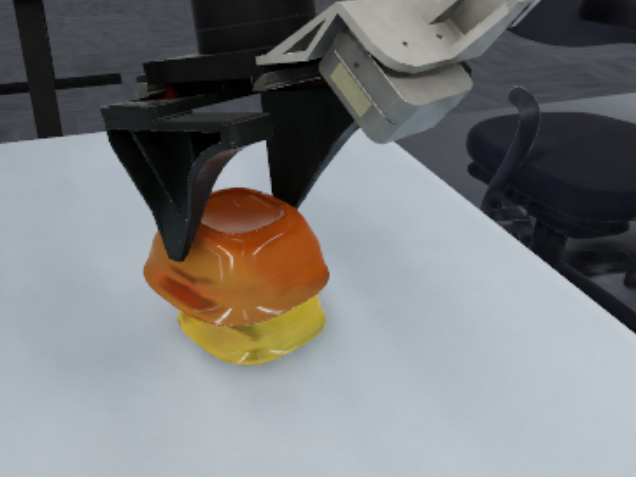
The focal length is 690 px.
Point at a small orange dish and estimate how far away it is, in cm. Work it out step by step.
Pixel: (235, 279)
Endpoints: (175, 307), (302, 215)
Size in pixels = sqrt((302 - 175)^2 + (307 - 215)^2) = 157 px
Real size: about 8.5 cm
Depth = focal length * real size / size in pixels = 690 * 8.5 / 157 = 37.4 cm
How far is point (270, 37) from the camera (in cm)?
29.7
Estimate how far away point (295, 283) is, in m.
0.367
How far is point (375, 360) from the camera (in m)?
0.458
